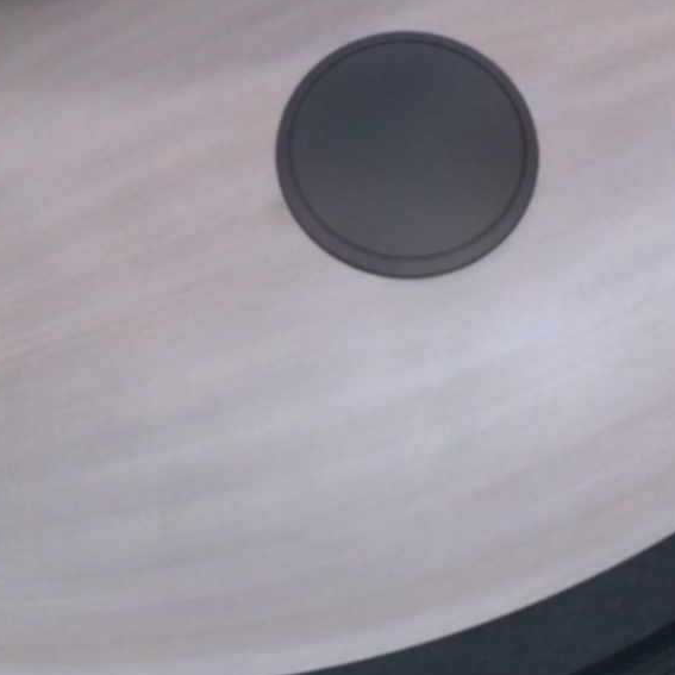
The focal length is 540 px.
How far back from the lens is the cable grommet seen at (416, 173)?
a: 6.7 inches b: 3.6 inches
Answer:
b
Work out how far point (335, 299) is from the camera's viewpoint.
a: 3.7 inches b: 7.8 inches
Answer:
a
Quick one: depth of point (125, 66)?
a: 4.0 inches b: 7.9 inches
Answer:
a
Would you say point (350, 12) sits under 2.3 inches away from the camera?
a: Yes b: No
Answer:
b
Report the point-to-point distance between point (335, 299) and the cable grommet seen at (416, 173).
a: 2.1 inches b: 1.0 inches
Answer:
b
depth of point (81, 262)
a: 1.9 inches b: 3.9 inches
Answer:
b
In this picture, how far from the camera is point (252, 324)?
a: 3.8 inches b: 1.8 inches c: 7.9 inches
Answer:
a
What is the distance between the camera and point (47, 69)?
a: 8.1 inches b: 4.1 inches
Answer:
b
